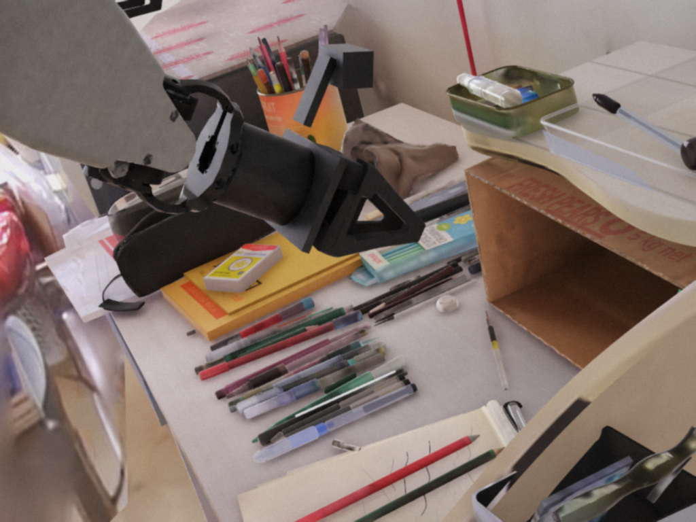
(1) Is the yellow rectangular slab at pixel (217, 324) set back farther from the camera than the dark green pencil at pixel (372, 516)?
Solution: Yes.
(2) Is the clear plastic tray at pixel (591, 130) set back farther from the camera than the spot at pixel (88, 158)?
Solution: Yes.
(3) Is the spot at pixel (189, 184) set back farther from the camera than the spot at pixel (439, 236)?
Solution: No.
